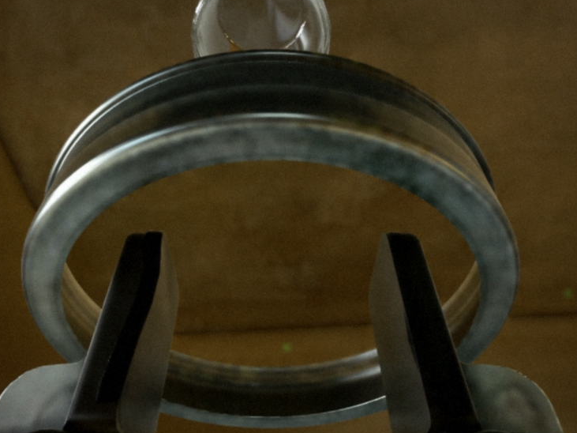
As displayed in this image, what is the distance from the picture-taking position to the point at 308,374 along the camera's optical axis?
4.96 inches

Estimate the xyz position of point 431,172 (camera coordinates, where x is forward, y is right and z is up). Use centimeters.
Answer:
(6.5, 1.9, 0.6)

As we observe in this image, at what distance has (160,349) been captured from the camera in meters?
0.09

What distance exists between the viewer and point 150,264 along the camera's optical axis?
84 millimetres

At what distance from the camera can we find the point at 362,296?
555 millimetres

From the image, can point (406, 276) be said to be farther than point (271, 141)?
Yes

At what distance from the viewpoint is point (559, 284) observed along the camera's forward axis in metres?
0.55

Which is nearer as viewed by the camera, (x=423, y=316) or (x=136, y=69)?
(x=423, y=316)

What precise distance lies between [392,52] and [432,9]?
3.9 cm

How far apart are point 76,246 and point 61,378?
1.495 ft

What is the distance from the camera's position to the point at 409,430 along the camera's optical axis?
0.08 metres

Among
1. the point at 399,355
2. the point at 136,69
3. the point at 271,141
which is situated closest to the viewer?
the point at 271,141

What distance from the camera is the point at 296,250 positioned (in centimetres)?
50.4

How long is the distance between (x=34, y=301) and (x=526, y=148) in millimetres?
437

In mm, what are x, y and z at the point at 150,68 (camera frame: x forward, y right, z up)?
(369, -106, 113)

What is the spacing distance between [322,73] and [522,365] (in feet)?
1.85

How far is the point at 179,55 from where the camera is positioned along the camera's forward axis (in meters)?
0.36
